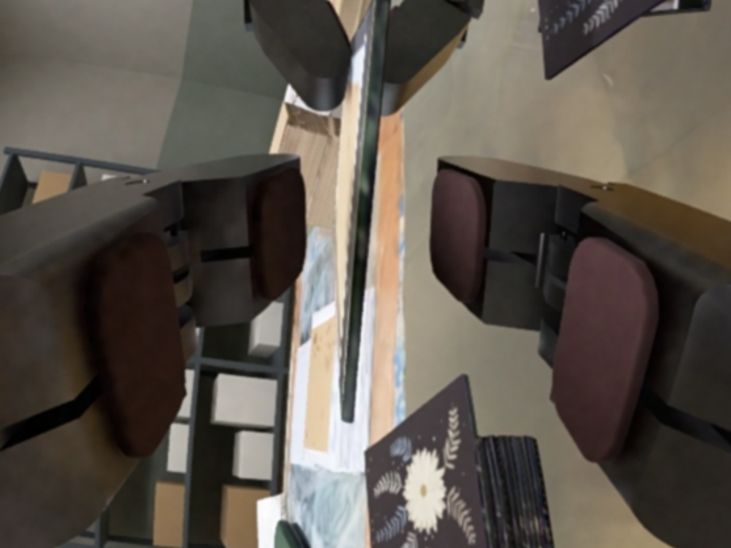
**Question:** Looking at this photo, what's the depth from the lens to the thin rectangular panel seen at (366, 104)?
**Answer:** roughly 11.8 centimeters

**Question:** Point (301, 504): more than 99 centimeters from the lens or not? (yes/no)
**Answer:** no

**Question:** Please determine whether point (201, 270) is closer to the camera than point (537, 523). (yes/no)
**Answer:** yes

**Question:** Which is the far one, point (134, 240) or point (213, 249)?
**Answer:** point (213, 249)

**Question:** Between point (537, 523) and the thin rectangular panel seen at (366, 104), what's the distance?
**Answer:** roughly 25.9 centimeters

